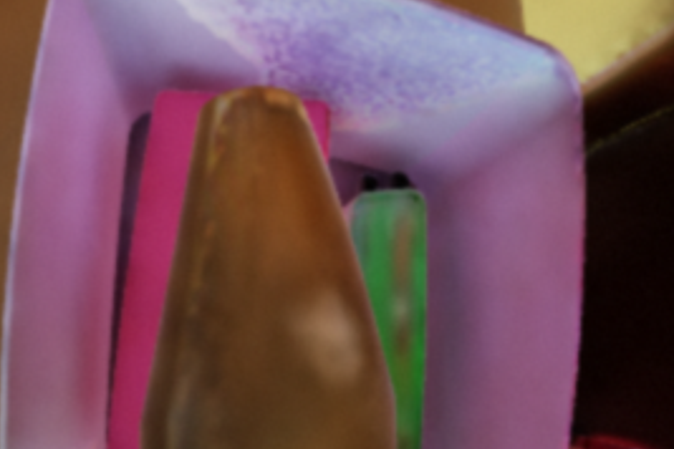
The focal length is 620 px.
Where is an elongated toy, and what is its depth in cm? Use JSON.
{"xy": [263, 397], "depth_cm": 6.9}
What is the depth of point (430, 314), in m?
0.220
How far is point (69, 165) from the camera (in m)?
0.153
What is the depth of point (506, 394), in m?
0.166
